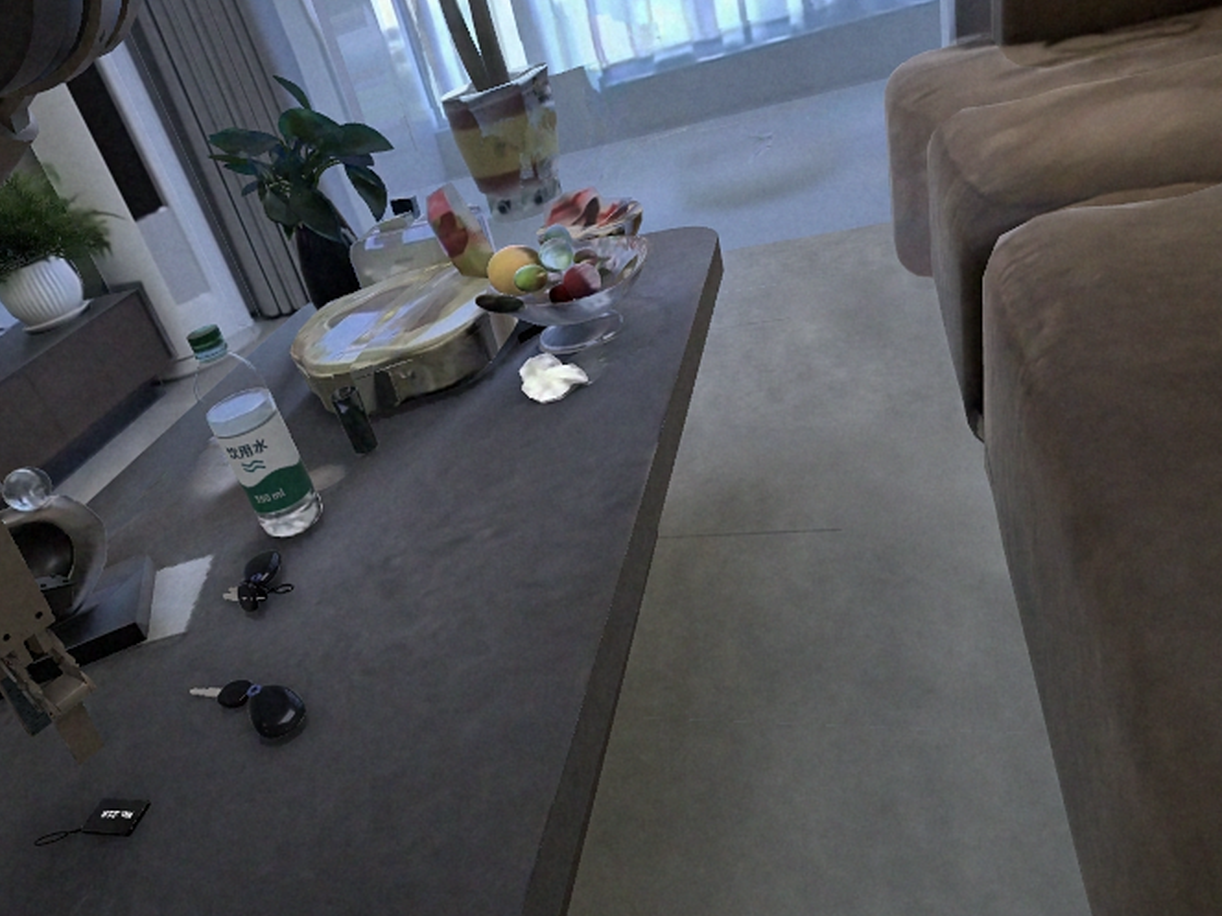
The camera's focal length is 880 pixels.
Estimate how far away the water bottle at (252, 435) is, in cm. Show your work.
True size ~ 20.5 cm
Edges: (210, 350), (301, 532)
Apparent size = sqrt((301 - 210)**2 + (532 - 350)**2) = 203 px
Depth = focal length * true size / apparent size = 880 * 20.5 / 203 = 88.9 cm
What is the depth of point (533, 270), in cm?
101.1
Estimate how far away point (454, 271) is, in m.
1.254
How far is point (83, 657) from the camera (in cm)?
82.2
